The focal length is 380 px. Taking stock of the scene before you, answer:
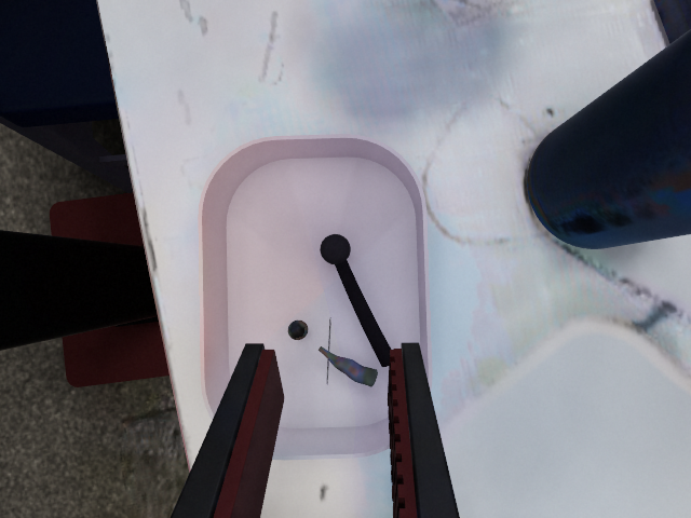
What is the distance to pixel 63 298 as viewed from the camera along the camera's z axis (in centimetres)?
61.3

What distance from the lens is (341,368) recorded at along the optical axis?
0.180 meters

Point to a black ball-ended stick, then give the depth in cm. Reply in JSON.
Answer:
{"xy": [330, 246], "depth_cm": 17.8}

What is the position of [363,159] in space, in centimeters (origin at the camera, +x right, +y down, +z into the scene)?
(0.9, -4.8, 18.6)

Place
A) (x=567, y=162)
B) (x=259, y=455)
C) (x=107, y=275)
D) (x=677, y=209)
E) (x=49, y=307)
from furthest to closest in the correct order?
(x=107, y=275), (x=49, y=307), (x=567, y=162), (x=677, y=209), (x=259, y=455)

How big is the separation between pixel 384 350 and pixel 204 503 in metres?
0.120

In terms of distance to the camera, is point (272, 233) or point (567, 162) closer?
point (567, 162)

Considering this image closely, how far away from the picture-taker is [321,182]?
190mm

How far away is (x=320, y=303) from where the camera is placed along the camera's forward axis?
188mm

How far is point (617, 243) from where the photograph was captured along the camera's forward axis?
0.513ft

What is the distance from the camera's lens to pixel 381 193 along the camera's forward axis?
18.8cm

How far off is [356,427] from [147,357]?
3.179 feet

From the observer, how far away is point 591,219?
0.146 m

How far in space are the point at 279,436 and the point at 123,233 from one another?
3.272 feet

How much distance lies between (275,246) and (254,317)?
0.119 feet

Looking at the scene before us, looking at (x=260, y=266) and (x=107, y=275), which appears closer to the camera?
(x=260, y=266)

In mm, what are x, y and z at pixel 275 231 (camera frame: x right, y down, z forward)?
(-34, -13, 191)

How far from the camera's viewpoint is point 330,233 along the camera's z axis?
7.45 inches
